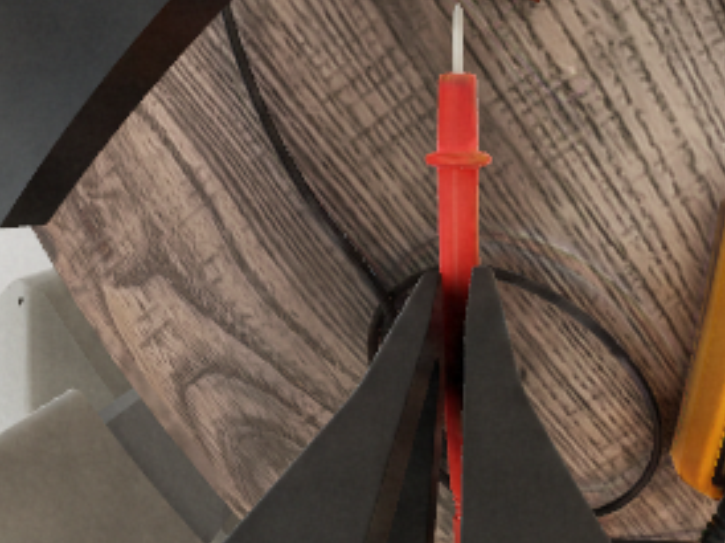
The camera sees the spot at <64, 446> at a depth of 365 mm.
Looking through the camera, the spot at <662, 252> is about 140 mm away.
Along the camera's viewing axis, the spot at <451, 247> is 116 mm out.
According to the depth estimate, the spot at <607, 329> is 147 mm from the camera.
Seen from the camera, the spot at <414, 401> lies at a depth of 92 mm.
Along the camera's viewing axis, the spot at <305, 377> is 167 mm out.
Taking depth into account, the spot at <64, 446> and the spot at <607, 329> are 341 mm apart.
